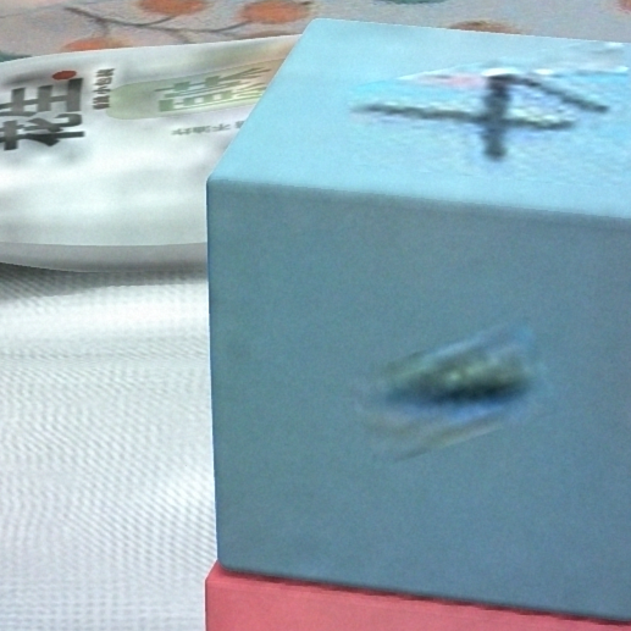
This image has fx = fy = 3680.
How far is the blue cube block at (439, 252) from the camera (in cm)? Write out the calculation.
Real span: about 9.5 cm
Opposite edges: (439, 28), (439, 597)
Apparent span = 597 - 28 = 569 px
Distance = focal length * real span / apparent span = 3680 * 9.5 / 569 = 61.4 cm
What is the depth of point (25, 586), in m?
0.804
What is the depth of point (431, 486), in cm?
57.1
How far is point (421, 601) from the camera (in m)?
0.582
